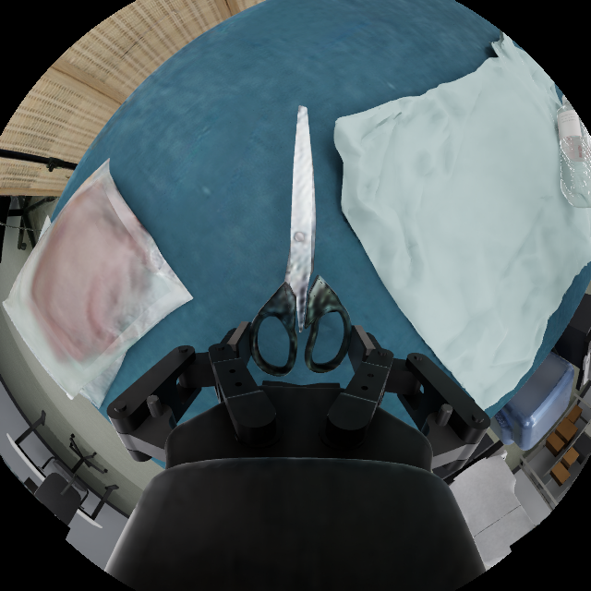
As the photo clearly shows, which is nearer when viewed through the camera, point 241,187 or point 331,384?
point 331,384

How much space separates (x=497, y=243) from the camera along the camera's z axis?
17.6 cm

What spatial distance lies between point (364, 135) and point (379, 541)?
0.21 m

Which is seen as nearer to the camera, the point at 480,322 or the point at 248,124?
the point at 248,124

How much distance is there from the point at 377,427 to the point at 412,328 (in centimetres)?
17.6

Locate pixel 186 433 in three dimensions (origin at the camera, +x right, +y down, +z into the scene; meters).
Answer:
(-0.033, 0.041, 0.056)

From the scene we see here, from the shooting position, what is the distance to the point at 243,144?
173 millimetres

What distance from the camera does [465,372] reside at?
0.694 feet

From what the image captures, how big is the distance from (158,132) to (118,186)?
0.07m

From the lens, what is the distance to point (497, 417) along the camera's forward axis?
380 mm

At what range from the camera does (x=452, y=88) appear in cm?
13.4

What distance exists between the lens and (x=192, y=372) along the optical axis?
102 millimetres

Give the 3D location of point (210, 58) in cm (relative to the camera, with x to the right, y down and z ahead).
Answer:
(-9.3, -25.7, 14.3)

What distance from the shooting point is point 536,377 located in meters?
0.31

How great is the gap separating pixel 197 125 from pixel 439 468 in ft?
2.21

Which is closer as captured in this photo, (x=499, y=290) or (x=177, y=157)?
(x=177, y=157)

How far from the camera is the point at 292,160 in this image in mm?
176
